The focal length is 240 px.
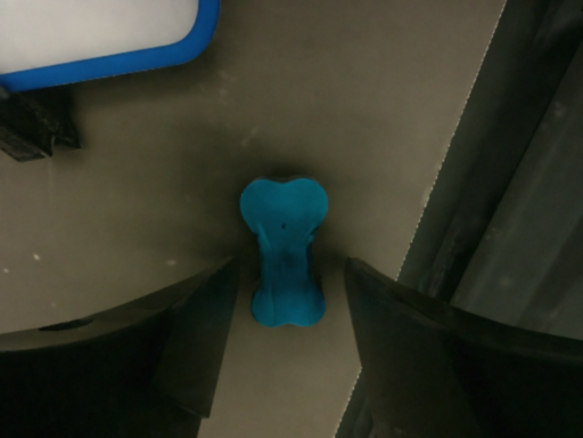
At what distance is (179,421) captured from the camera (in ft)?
0.215

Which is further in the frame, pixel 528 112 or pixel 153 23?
pixel 528 112

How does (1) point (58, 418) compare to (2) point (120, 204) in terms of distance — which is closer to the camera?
(1) point (58, 418)

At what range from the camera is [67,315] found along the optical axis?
138 millimetres

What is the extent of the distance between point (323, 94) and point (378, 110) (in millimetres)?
26

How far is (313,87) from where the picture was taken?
0.341ft

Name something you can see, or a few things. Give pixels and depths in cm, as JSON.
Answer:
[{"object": "blue bone-shaped whiteboard eraser", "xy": [297, 197], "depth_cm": 9.9}]

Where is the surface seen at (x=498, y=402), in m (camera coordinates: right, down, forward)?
(0.031, 0.027, 0.035)

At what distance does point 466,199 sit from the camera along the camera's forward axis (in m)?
0.142

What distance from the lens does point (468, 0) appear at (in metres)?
0.095

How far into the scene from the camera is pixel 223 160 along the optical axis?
0.113 m

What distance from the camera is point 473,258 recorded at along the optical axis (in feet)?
0.422

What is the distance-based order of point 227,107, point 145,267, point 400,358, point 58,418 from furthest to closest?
1. point 145,267
2. point 227,107
3. point 400,358
4. point 58,418

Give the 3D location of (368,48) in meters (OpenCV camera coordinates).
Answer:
(0.032, -0.071, 0.100)

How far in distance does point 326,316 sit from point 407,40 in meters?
0.140

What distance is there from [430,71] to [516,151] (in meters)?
0.061

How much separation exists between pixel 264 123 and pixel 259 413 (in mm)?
184

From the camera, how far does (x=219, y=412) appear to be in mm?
162
